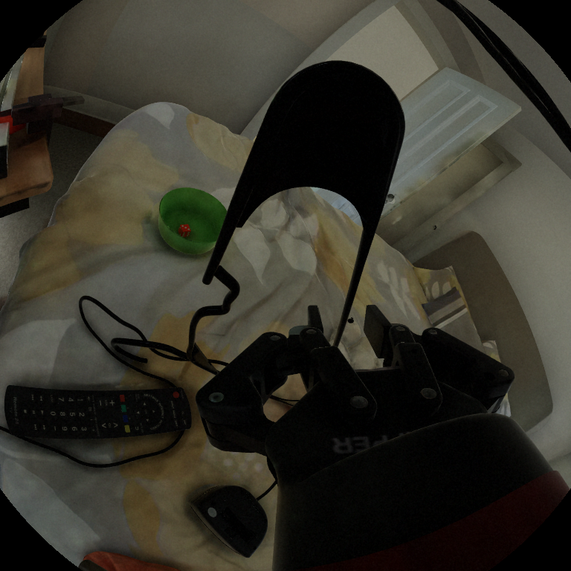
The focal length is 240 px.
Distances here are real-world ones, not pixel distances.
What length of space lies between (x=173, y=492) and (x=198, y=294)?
26.1 cm

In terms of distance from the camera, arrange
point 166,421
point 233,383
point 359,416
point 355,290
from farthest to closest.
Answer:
point 166,421 → point 355,290 → point 233,383 → point 359,416

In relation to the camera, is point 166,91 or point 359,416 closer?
point 359,416

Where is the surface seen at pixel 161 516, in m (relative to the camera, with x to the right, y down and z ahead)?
(-0.133, 0.248, 0.148)

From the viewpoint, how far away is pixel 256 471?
0.844 ft

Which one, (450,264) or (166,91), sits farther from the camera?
(450,264)

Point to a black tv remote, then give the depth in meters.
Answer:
(53,419), 0.124 meters

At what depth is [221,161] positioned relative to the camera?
0.538 meters

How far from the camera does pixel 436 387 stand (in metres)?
0.068

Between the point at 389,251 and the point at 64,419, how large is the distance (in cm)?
149.8

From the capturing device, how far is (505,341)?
1169mm

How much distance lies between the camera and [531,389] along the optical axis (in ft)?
2.969

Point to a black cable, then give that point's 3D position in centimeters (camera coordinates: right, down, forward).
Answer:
[123, 321], at (-14.2, 3.2, 17.7)

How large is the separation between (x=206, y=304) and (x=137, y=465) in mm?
230

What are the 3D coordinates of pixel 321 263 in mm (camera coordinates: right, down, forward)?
(96, -58, 636)

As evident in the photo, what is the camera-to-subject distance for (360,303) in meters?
0.695

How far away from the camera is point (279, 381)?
11.7 centimetres

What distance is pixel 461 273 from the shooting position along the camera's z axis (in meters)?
1.551

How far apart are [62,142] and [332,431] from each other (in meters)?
1.822
